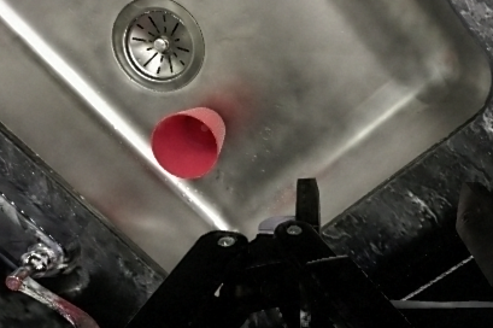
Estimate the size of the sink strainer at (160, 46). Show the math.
Real size: about 8.3 cm
Edges: (160, 10), (160, 78)
Apparent size = 78 - 10 = 68 px
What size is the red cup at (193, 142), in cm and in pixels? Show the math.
Real size: about 8.1 cm
Edges: (150, 142), (222, 142)
Apparent size = 222 - 150 = 72 px
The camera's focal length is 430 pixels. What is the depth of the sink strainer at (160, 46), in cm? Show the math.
Depth = focal length * real size / apparent size = 430 * 8.3 / 68 = 52.5 cm
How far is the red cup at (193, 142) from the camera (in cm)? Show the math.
Depth = focal length * real size / apparent size = 430 * 8.1 / 72 = 48.4 cm
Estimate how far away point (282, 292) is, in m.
0.12
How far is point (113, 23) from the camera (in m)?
0.52
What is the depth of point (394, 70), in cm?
52.5
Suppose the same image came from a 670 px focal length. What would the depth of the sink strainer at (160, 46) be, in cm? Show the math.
Depth = focal length * real size / apparent size = 670 * 8.3 / 68 = 81.8 cm
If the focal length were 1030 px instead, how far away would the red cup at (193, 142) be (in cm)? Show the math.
Depth = focal length * real size / apparent size = 1030 * 8.1 / 72 = 115.9 cm
